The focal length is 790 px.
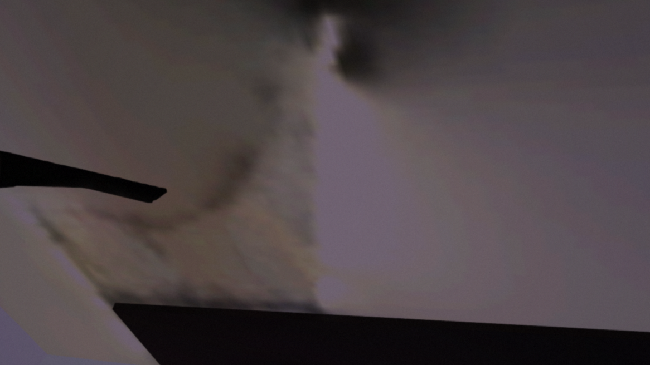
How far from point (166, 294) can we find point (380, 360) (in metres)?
0.11

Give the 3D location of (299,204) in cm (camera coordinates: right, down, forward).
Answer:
(-1.0, 0.9, 31.9)

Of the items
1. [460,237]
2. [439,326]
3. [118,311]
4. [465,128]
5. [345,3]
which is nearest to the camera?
[345,3]

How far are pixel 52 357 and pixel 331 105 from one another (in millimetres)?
329

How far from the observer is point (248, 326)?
40.3 cm

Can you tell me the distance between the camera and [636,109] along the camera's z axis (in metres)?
0.24

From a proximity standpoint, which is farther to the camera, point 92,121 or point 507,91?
point 92,121

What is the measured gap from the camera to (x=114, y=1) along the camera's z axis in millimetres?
256

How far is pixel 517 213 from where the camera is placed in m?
0.29

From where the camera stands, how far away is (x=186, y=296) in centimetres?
40.2

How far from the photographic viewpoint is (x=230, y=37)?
0.842 feet

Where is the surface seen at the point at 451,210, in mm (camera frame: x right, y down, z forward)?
(48, 10, 300)

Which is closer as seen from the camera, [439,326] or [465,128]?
[465,128]

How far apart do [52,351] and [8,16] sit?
0.969 ft

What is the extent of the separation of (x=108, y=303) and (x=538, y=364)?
22.6 cm

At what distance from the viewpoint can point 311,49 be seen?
0.25 m

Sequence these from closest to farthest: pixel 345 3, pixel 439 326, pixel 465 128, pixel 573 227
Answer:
pixel 345 3, pixel 465 128, pixel 573 227, pixel 439 326

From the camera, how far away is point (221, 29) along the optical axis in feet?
0.84

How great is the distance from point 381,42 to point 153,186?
13.4 cm

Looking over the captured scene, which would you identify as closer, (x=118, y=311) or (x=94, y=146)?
(x=94, y=146)

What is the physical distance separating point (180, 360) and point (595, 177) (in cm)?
27.7

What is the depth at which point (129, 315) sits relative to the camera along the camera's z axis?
1.393ft

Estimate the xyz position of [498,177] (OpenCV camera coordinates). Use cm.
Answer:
(6.2, -0.2, 28.0)
